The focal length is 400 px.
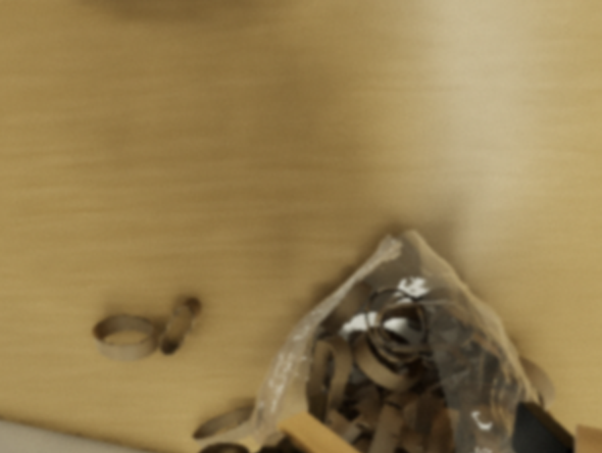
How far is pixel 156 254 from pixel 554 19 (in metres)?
0.239

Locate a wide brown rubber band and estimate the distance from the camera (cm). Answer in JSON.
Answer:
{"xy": [364, 360], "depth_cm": 20.5}

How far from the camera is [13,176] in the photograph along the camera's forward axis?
0.859 feet

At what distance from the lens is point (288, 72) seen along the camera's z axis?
8.63 inches

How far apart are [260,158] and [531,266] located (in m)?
0.168

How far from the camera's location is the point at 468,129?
0.210 meters

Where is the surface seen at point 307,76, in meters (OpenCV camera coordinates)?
(0.009, -0.065, 0.218)

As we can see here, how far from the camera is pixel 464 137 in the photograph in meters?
0.211

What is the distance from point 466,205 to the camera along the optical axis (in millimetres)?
220

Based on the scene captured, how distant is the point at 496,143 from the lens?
0.685 ft

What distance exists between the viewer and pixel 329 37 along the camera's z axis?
21.2 centimetres

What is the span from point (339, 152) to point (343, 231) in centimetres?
4.3

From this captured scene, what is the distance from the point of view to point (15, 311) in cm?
29.4

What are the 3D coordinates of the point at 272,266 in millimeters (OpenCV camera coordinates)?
(-13, 30, 251)
